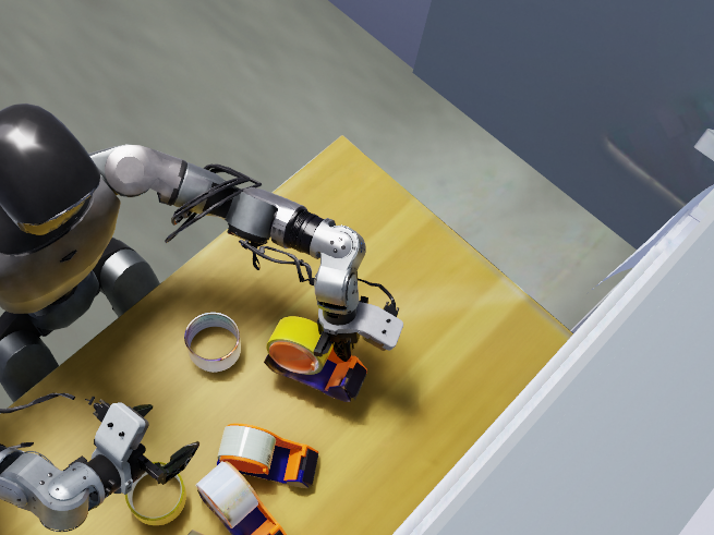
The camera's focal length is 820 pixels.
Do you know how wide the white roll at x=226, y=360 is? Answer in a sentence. The real width of the white roll at x=226, y=360 is roughly 0.3 ft.
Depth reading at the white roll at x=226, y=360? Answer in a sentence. Measured from the camera, the white roll at x=226, y=360 is 4.2 ft away.
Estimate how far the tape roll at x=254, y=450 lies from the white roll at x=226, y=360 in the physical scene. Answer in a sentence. The Euclidean distance from the white roll at x=226, y=360 to the tape roll at x=254, y=450 measures 0.5 ft.
